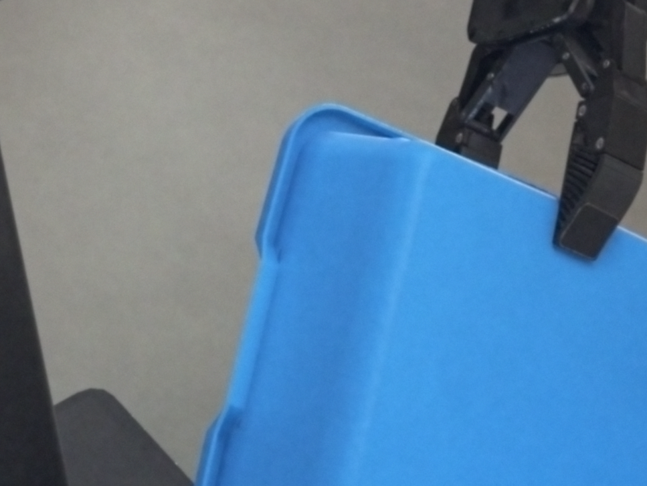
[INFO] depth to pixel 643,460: 27.6 in
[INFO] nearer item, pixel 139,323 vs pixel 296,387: Pixel 296,387
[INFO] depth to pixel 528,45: 29.4 in
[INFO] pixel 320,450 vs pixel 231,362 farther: Pixel 231,362
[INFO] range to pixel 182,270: 100.4 in
